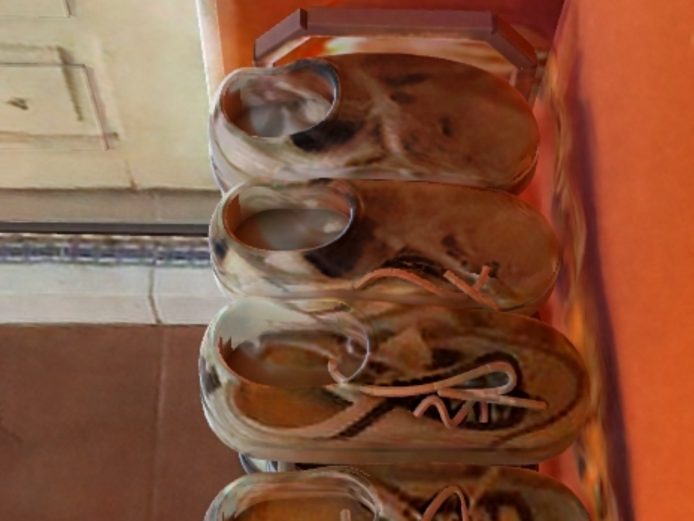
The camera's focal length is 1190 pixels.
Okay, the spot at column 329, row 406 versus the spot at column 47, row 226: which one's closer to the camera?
The spot at column 329, row 406, it seems.
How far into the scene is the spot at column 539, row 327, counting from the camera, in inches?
32.9 in or so.
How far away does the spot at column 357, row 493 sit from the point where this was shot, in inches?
Roughly 30.7 in.
